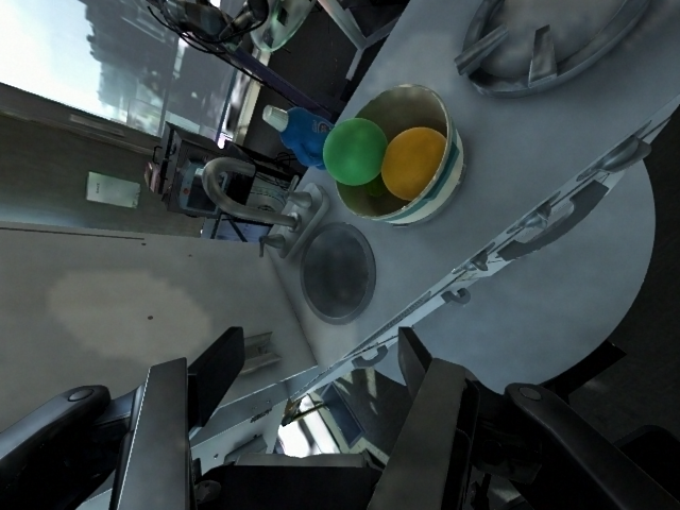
quick q: the green ball at pixel (352, 139) under 30 centimetres from the cam? True or false?
true
More than 23 centimetres between the camera and point (261, 438)? True or false?
true
Measure the straight-line distance from the green ball at pixel (352, 139) to point (523, 392). Report lengths in cm.
19.7
Please tell me the depth of point (523, 392) as seen from the camera. Report lengths in cm.
6.6
Point (78, 432) or point (188, 147), farther from camera?
point (188, 147)
